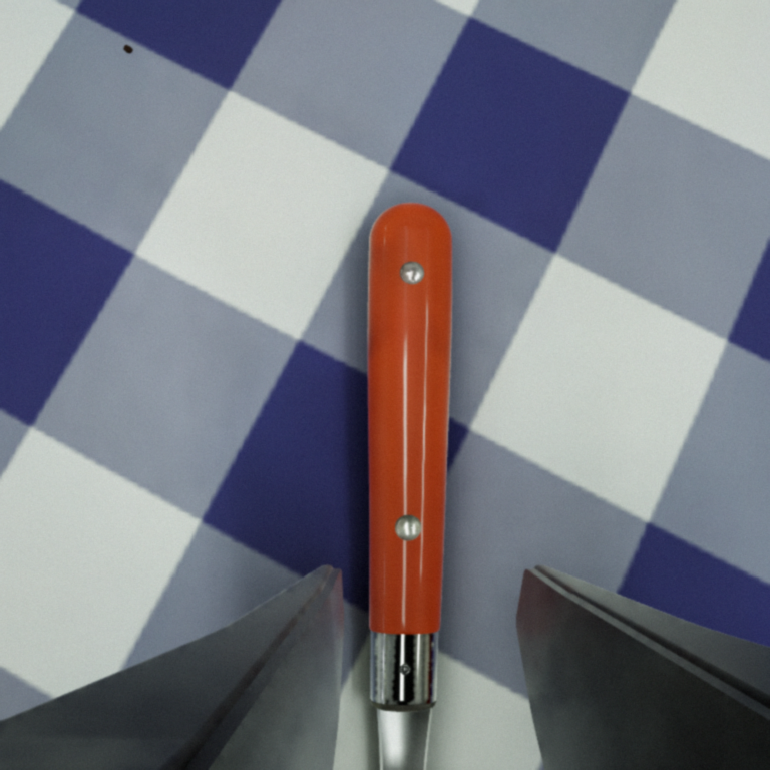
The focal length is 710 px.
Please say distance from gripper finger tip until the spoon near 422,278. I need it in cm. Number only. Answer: 6.8
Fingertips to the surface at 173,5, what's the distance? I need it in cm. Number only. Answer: 14.8
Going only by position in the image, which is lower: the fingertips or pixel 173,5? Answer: the fingertips
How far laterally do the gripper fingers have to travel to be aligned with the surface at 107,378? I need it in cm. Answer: 6.6 to the left
